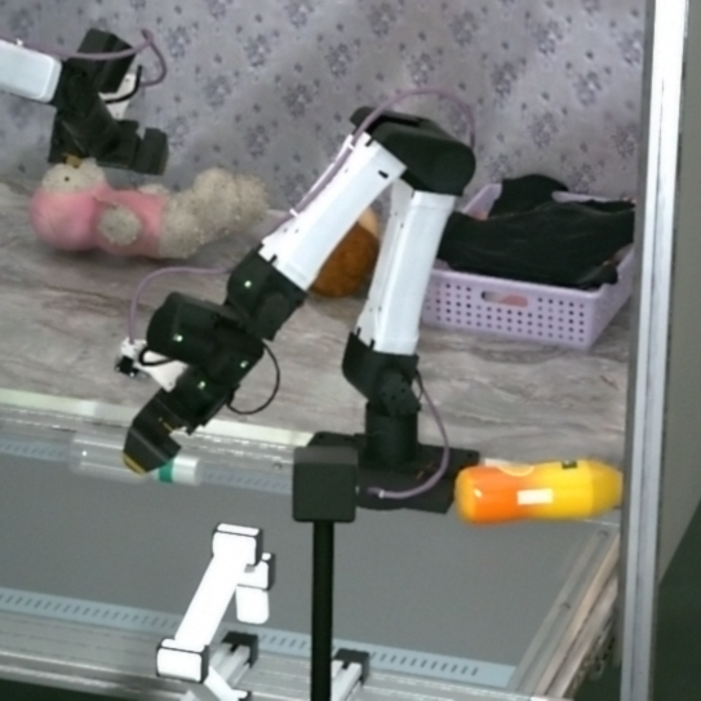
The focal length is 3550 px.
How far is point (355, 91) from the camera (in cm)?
484.2
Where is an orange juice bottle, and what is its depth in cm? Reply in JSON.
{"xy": [589, 480], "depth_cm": 398.7}
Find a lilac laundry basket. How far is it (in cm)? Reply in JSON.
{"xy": [549, 332], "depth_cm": 448.8}
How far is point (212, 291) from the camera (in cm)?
464.2
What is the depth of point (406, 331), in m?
4.039
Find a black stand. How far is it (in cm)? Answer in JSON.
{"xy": [320, 478], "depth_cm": 285.4}
